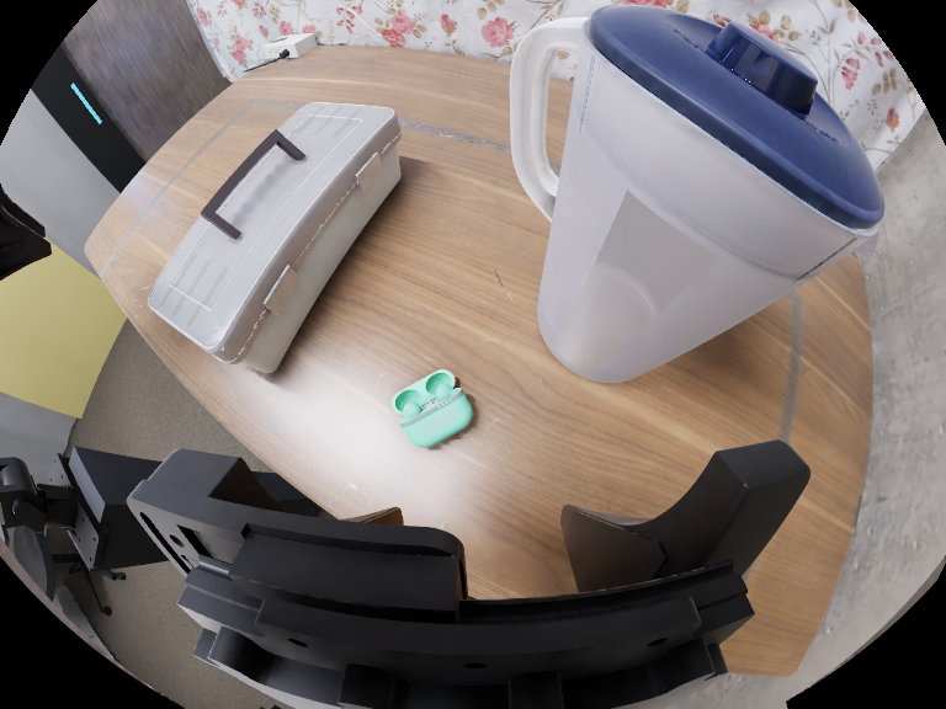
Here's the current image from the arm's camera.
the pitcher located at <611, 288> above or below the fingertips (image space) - above
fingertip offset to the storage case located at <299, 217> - 15.5 centimetres left, 12.6 centimetres up and 18.1 centimetres forward
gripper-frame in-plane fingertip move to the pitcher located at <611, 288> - 6.8 centimetres right and 8.8 centimetres up
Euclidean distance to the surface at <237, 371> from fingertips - 31.6 centimetres
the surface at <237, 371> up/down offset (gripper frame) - 2.2 centimetres down
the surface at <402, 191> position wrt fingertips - 9.5 centimetres left, 14.5 centimetres up and 33.6 centimetres forward
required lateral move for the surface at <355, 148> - left
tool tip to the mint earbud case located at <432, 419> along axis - 12.8 centimetres
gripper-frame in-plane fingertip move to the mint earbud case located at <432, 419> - 3.8 centimetres left and 3.6 centimetres down
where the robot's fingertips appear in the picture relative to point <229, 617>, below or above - above
